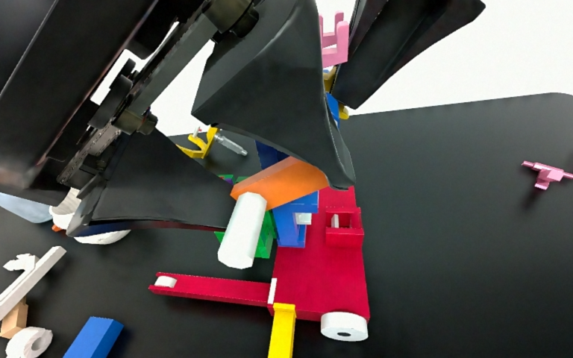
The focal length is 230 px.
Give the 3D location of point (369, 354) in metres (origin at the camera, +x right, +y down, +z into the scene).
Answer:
(0.075, 0.157, 0.203)

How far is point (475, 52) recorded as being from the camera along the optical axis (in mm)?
455

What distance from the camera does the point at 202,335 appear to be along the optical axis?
0.748 ft

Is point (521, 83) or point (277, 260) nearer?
point (277, 260)

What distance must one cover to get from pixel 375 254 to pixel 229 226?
0.738 ft

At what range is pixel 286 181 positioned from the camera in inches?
4.30

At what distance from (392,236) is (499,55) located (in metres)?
0.47

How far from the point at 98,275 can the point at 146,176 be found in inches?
11.74

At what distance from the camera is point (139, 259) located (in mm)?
301

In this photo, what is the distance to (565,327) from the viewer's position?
0.20 meters

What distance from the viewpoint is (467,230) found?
0.28 metres

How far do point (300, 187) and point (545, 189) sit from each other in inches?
15.99

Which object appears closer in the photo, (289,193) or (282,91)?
(282,91)

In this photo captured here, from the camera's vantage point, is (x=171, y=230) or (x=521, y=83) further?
(x=521, y=83)

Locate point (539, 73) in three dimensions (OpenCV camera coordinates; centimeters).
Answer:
(54.1, -22.6, 48.5)

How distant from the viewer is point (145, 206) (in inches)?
3.43

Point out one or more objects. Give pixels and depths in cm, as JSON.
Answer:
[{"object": "leg", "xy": [224, 293], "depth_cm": 23.2}, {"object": "crank", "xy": [286, 177], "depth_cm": 10.7}, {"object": "white arched bracket", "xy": [7, 301], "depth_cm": 25.0}, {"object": "yellow branching bracket", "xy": [222, 140], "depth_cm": 43.7}, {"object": "blue block", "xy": [89, 342], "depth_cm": 21.6}]

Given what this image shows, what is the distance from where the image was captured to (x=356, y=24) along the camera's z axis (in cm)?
11.4
